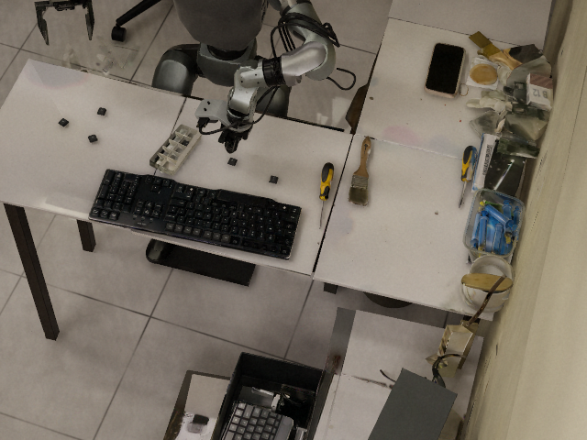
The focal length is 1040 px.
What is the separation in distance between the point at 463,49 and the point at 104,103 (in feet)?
2.862

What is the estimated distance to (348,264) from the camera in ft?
7.152

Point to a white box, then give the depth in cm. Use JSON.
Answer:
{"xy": [482, 168], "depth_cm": 229.6}

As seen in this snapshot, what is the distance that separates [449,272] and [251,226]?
42.8 centimetres

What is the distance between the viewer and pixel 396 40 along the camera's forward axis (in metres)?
2.551

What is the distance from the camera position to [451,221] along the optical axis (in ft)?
7.399

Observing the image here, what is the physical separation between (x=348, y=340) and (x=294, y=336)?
606mm

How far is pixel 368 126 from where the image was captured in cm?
239.4

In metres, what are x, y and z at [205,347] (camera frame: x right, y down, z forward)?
(-0.239, 0.349, 2.838)

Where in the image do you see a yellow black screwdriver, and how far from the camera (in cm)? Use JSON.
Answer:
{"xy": [324, 193], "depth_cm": 225.3}

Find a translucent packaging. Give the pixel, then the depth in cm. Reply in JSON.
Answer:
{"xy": [516, 104], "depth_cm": 231.9}

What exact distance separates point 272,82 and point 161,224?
0.387 meters

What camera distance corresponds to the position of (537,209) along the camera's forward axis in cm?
200.2

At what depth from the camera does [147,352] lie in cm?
282.2

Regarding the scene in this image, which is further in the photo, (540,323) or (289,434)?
(289,434)

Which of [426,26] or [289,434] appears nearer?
[289,434]

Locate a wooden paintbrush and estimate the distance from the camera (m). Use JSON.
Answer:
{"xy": [359, 187], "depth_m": 2.280}

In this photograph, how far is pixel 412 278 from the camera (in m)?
2.169

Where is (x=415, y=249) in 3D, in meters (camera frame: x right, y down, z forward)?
(0.260, 0.063, 2.209)

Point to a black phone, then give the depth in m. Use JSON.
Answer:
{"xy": [439, 81], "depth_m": 2.465}

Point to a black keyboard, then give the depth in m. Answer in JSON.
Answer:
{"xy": [207, 209], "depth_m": 2.217}

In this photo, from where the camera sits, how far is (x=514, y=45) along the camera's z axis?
2562 mm
